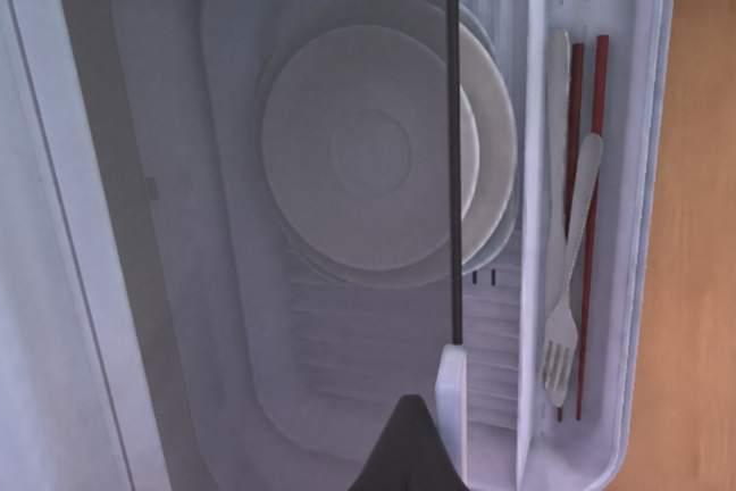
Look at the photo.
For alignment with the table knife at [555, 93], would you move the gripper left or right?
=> Right
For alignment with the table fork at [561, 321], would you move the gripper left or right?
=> Right
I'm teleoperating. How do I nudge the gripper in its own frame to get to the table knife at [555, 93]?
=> Right 0.084 m / up 0.051 m / forward 0.199 m
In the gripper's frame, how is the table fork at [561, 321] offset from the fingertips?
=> Right 0.097 m / down 0.089 m / forward 0.171 m
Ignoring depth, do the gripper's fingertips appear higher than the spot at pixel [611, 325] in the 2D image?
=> No
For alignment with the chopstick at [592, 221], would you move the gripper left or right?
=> Right
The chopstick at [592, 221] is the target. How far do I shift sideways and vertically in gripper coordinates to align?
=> Right 0.110 m / down 0.022 m
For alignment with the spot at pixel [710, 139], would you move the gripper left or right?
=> Right
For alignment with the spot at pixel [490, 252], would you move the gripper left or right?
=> Right
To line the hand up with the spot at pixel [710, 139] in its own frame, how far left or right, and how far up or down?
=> Right 0.185 m / up 0.023 m
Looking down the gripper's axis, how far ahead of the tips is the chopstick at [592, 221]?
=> Approx. 0.180 m
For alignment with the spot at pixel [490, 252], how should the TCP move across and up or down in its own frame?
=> Right 0.048 m / down 0.041 m
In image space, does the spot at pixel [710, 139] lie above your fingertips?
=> Yes
